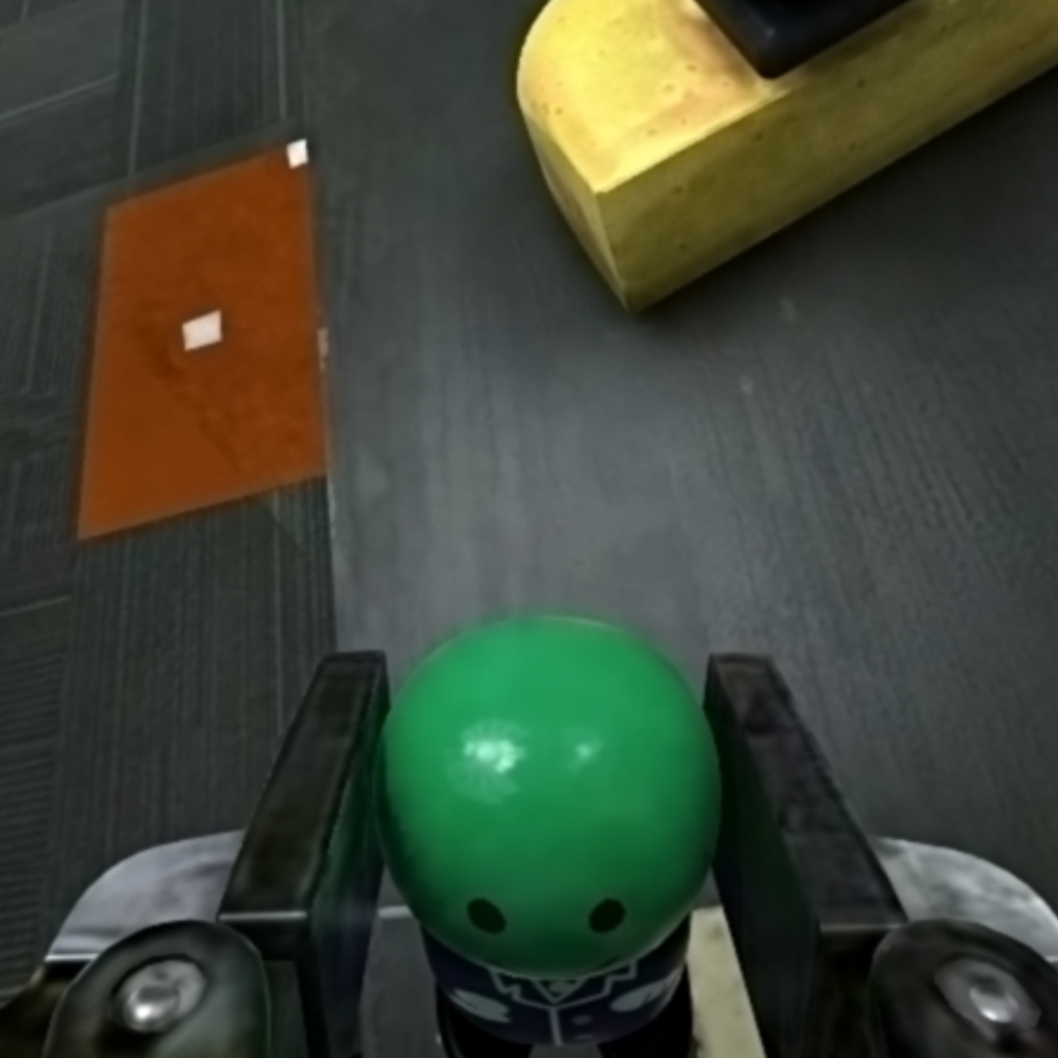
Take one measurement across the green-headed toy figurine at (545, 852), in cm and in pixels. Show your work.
True span ≈ 3.0 cm
Edge pixels: (381, 850), (713, 855)
Span in the image = sqrt((713 - 381)^2 + (855 - 850)^2) = 332 px
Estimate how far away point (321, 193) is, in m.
0.283
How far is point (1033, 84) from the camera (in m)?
0.229
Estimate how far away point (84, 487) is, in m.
1.245
